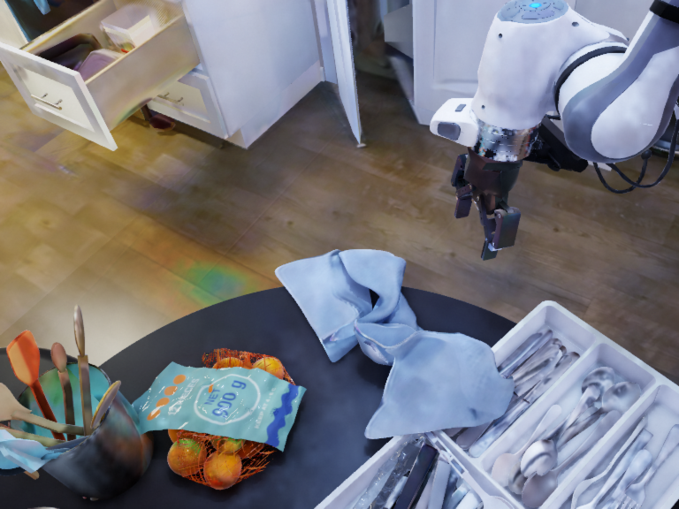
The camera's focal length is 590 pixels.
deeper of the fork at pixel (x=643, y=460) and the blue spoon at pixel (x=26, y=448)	The fork.
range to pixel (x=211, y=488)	33 in.
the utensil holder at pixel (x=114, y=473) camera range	31 in.
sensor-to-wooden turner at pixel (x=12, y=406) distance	29 in.
